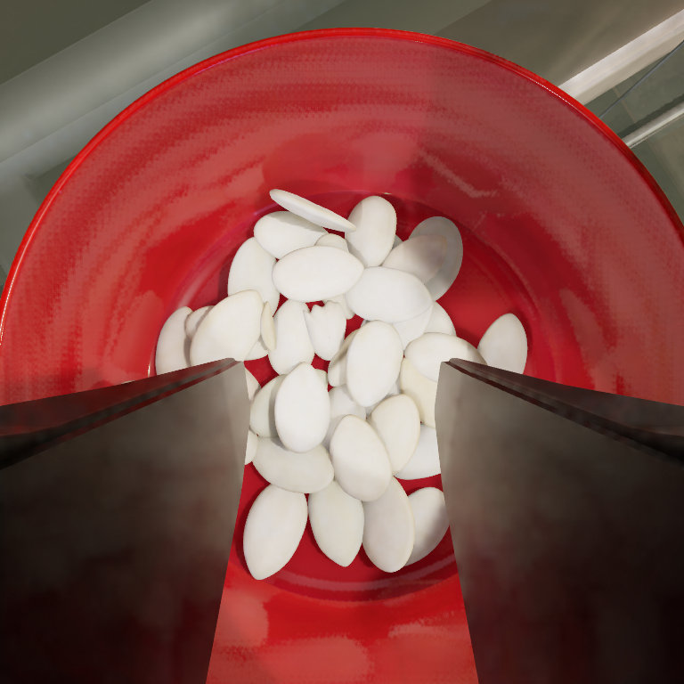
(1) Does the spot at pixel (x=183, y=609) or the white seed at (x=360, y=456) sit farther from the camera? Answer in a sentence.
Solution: In this photo, of the spot at pixel (x=183, y=609) and the white seed at (x=360, y=456), the more distant one is the white seed at (x=360, y=456).
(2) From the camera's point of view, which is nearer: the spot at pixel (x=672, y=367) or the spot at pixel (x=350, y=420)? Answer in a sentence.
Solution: Out of the spot at pixel (x=672, y=367) and the spot at pixel (x=350, y=420), closest to the camera is the spot at pixel (x=672, y=367).
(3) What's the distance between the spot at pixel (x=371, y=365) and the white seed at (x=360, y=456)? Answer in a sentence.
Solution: The white seed at (x=360, y=456) lies at a distance from the spot at pixel (x=371, y=365) of about 2.0 cm.
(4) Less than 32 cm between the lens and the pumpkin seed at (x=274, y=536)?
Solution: Yes
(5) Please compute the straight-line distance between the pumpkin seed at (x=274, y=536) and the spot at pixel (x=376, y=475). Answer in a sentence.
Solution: The pumpkin seed at (x=274, y=536) and the spot at pixel (x=376, y=475) are 2.5 cm apart.
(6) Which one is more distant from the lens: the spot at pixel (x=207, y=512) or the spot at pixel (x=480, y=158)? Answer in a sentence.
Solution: Looking at the spot at pixel (x=207, y=512) and the spot at pixel (x=480, y=158), the one further back is the spot at pixel (x=480, y=158).
